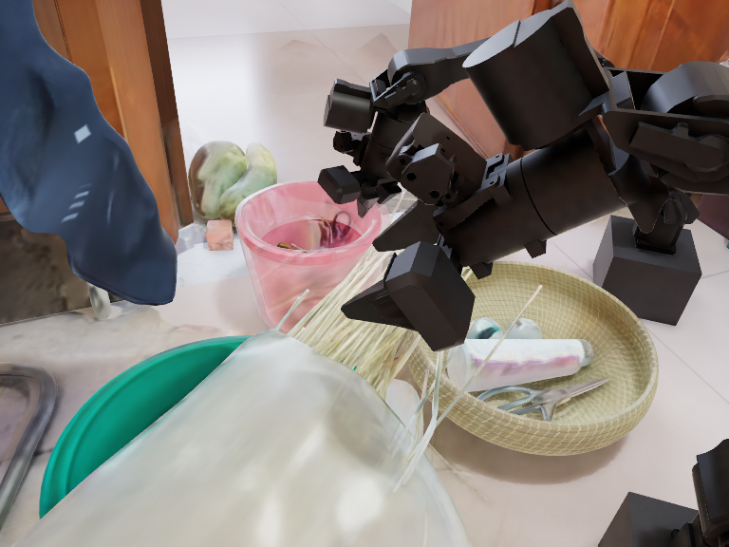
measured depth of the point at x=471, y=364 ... 81.8 centimetres
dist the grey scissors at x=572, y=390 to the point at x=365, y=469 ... 50.8 centimetres
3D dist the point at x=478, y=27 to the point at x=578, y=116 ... 127.8 centimetres
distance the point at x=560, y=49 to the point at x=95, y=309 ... 85.8 centimetres
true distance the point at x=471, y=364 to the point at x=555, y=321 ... 23.2 centimetres
